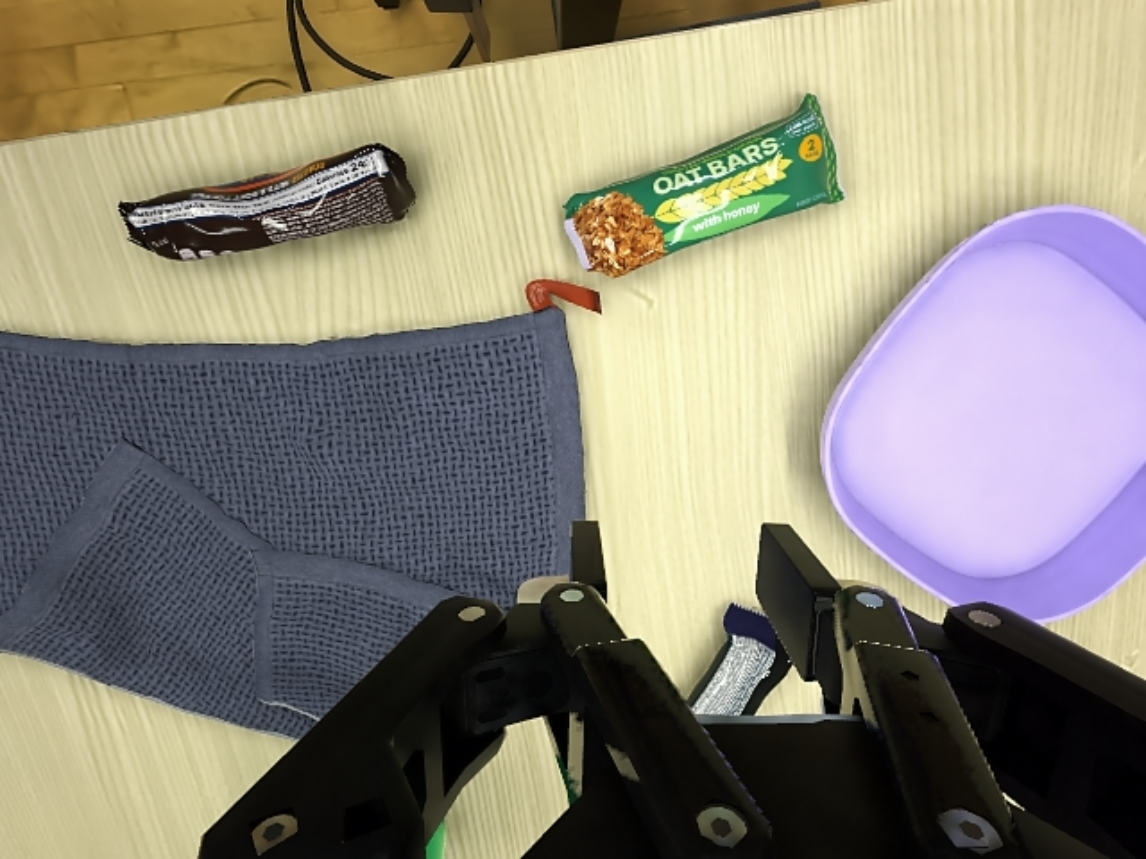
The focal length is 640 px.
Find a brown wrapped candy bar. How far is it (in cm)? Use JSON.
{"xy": [276, 199], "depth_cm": 27.7}
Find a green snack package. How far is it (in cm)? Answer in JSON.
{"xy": [806, 167], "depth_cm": 28.0}
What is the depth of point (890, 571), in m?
0.348
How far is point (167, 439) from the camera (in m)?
0.321
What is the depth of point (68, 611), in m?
0.337
